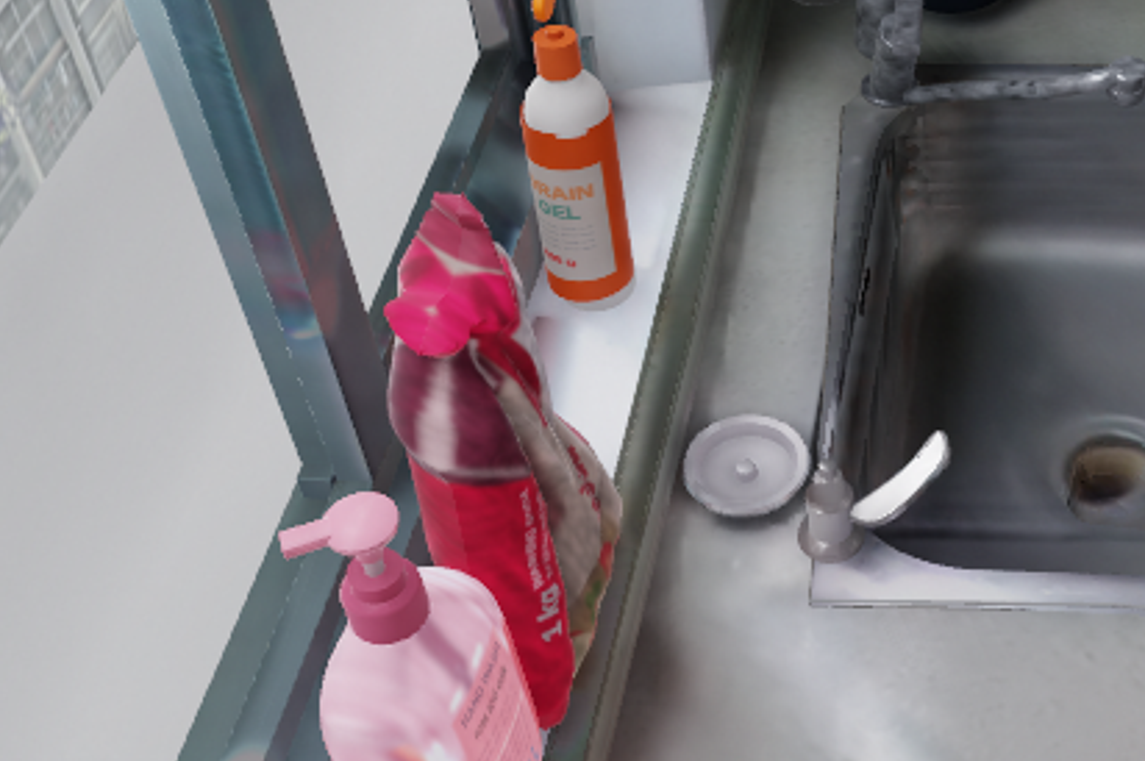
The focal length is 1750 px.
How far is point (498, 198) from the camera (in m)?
1.229
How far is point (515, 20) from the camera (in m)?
1.322
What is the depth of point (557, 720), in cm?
96.5
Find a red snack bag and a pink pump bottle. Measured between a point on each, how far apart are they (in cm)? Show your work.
Red snack bag: pixel (546, 490), depth ≈ 94.9 cm
Pink pump bottle: pixel (457, 737), depth ≈ 83.3 cm
Gap in the image plane ≈ 10.6 cm
Depth gap = 94.9 - 83.3 = 11.6 cm
Total distance = √(gap in the image plane² + depth gap²) = √(10.6² + 11.6²) = 15.7 cm
